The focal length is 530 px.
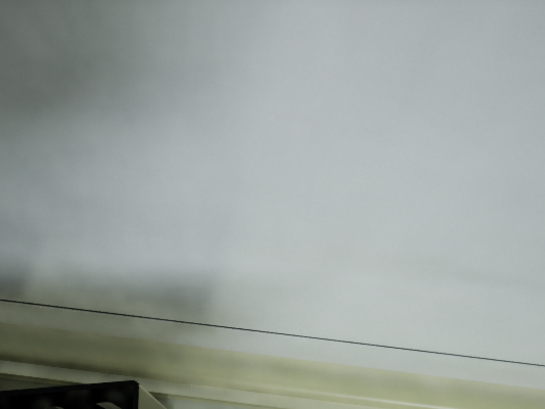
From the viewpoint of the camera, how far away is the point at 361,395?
0.723ft

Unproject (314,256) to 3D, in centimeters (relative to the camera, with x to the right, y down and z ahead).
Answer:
(1.0, 1.2, 12.2)

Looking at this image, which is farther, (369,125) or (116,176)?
(116,176)

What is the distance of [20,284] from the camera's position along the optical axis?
175 millimetres

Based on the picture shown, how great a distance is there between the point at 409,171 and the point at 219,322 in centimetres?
12.0

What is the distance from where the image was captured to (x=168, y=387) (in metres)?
0.242

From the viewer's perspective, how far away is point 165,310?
18.2 centimetres

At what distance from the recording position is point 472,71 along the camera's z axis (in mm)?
64

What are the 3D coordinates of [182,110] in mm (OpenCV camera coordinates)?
(-13, -14, 79)

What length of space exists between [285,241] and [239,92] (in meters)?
0.050

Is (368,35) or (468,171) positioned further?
(468,171)

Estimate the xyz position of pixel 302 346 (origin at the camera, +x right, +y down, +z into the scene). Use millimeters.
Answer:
(11, 54, 204)

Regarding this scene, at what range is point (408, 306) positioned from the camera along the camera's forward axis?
14.6 cm

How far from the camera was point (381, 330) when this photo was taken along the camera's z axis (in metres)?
0.171

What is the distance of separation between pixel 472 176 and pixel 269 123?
3.4cm

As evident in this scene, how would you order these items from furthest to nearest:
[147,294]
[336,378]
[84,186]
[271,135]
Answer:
[336,378] > [147,294] > [84,186] > [271,135]

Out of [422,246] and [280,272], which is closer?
[422,246]

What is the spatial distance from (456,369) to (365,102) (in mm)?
169

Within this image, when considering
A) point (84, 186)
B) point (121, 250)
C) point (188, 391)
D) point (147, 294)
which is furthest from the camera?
point (188, 391)

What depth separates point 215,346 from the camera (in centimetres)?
22.4

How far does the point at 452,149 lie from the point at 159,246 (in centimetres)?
7.6

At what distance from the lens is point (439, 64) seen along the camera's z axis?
2.51 inches

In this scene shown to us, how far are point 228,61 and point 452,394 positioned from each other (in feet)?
0.650
